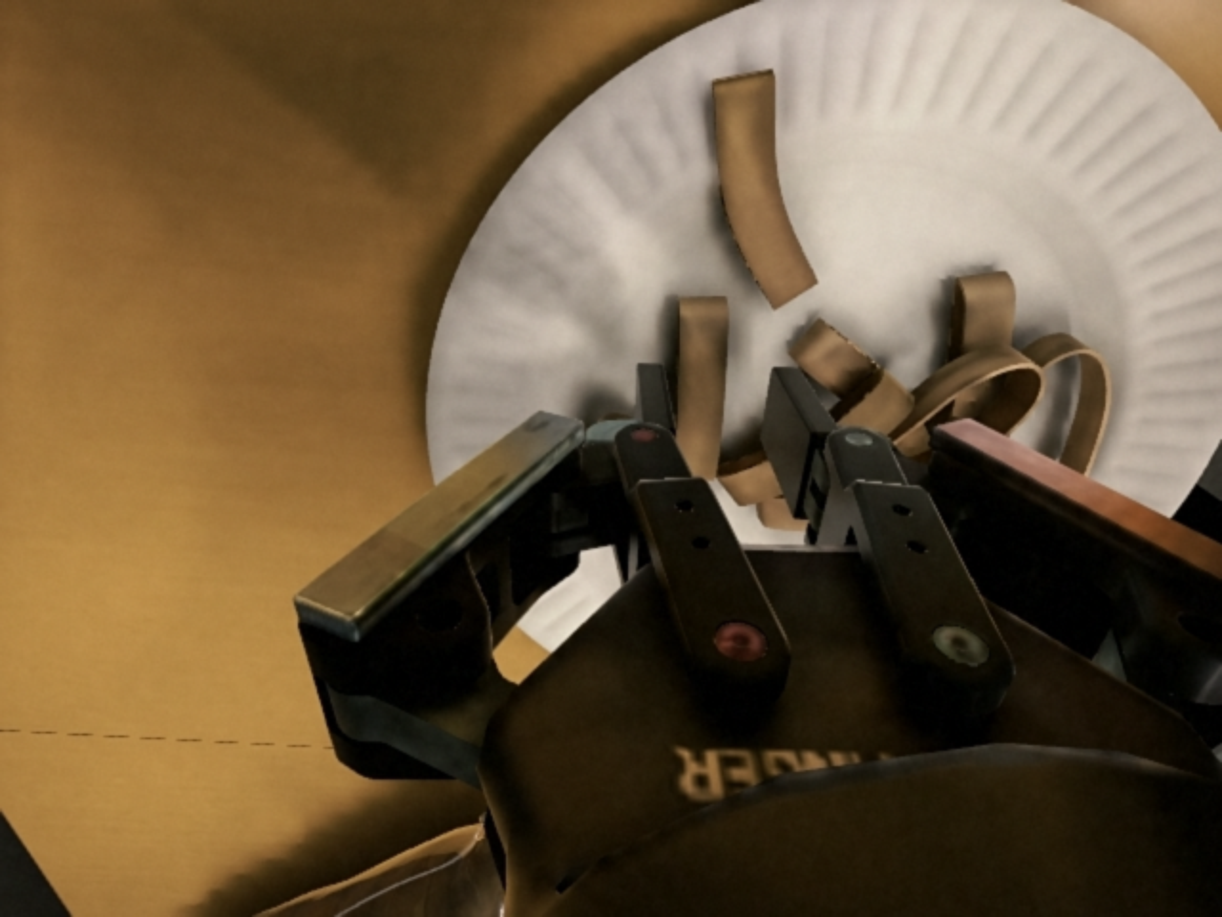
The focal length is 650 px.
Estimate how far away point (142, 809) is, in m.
0.303
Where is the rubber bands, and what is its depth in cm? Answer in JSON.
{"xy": [1087, 446], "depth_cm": 18.6}
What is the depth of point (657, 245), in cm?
16.9
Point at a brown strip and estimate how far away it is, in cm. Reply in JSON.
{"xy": [758, 243], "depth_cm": 16.1}
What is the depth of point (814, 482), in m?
0.137
